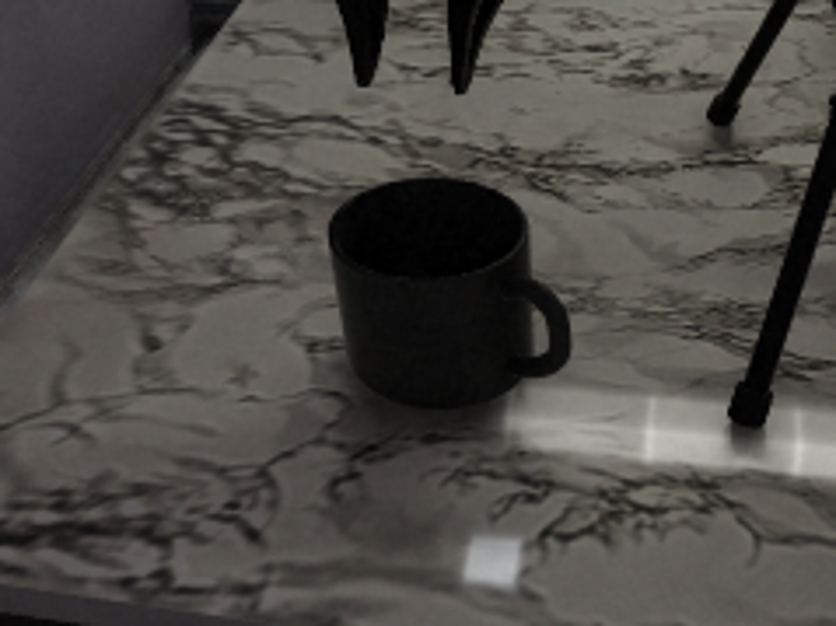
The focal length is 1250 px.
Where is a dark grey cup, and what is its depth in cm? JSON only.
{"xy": [442, 292], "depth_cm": 57.4}
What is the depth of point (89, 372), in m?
0.66
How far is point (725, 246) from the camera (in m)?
0.73
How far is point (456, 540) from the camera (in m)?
0.56
